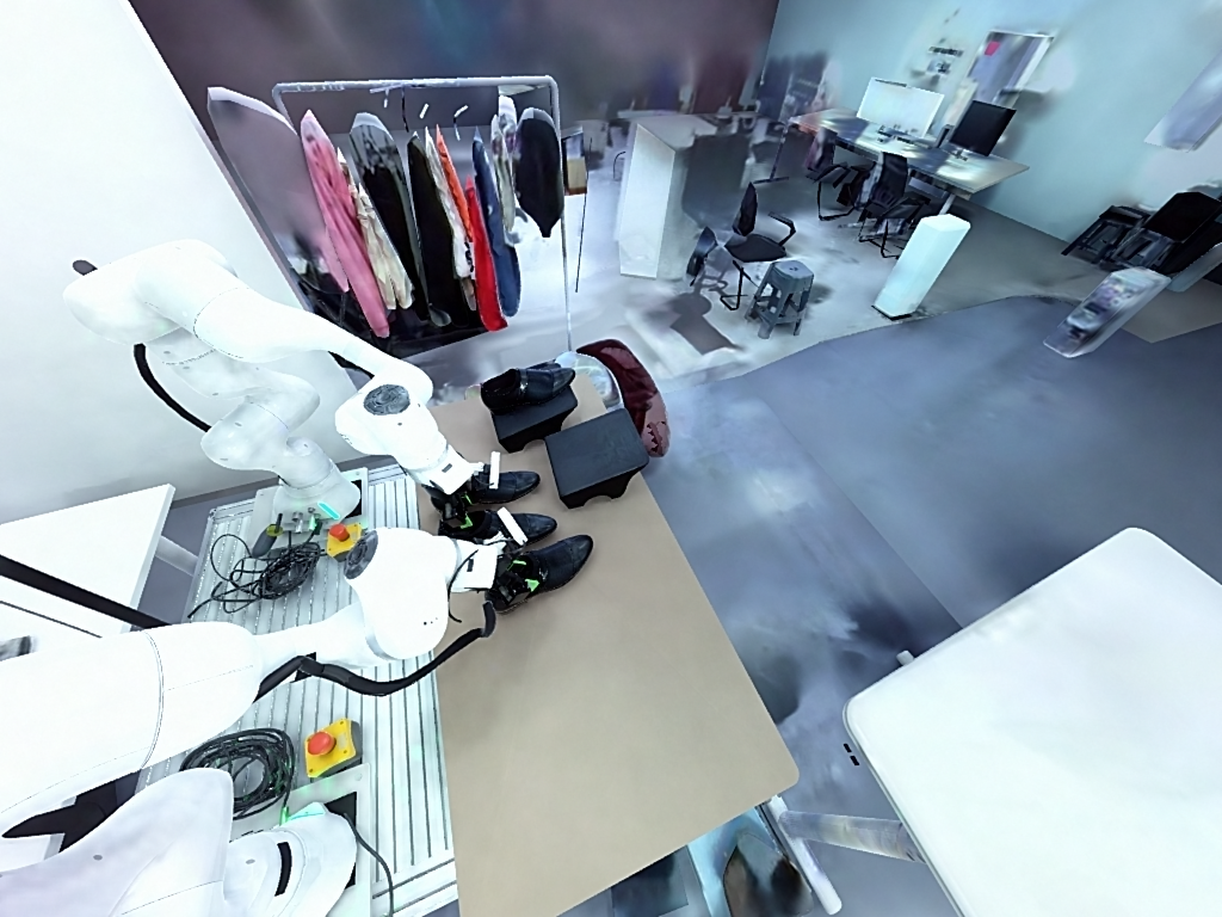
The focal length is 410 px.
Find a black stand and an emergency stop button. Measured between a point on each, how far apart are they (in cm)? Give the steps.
Black stand: pixel (606, 463), depth ≈ 106.2 cm
Emergency stop button: pixel (325, 762), depth ≈ 79.2 cm
Offset across the image ≈ 79.1 cm
Depth offset = 106.2 − 79.2 = 27.0 cm
Total distance = √(offset across the image² + depth offset²) = √(79.1² + 27.0²) = 83.6 cm
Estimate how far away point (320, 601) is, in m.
1.048
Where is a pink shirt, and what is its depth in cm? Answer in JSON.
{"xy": [332, 179], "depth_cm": 137.1}
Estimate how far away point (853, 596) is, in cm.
187.8
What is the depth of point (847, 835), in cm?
96.9
